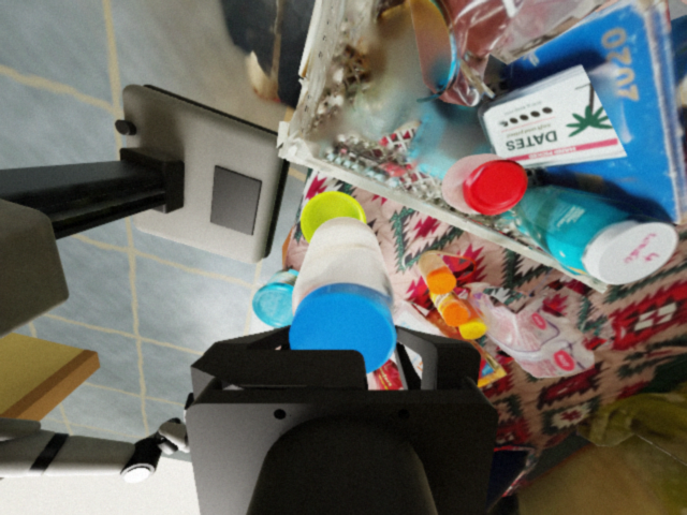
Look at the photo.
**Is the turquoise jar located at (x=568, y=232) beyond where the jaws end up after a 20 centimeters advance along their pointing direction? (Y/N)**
N.

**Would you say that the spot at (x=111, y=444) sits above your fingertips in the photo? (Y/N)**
N.

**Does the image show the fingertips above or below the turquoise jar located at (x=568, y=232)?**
Below.

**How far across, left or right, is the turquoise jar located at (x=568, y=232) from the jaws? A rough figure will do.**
Right by 30 centimeters.

